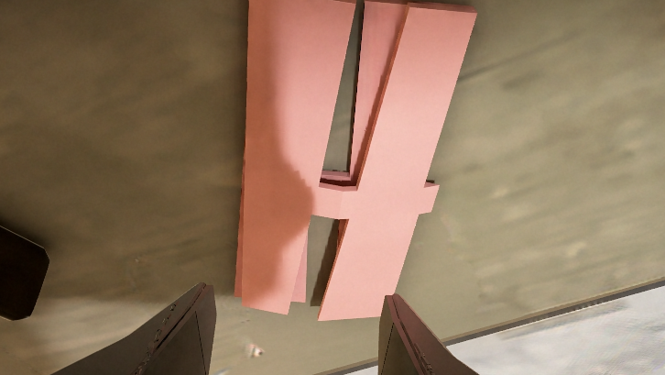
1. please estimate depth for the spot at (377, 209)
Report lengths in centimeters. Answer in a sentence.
The camera sees the spot at (377, 209) at a depth of 20 cm.
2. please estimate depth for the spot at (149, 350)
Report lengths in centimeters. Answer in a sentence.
The camera sees the spot at (149, 350) at a depth of 10 cm.
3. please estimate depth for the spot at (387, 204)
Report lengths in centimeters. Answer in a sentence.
The camera sees the spot at (387, 204) at a depth of 20 cm.
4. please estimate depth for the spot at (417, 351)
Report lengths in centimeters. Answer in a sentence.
The camera sees the spot at (417, 351) at a depth of 11 cm.
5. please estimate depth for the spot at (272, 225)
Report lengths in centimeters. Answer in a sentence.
The camera sees the spot at (272, 225) at a depth of 20 cm.
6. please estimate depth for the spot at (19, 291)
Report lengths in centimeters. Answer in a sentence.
The camera sees the spot at (19, 291) at a depth of 21 cm.
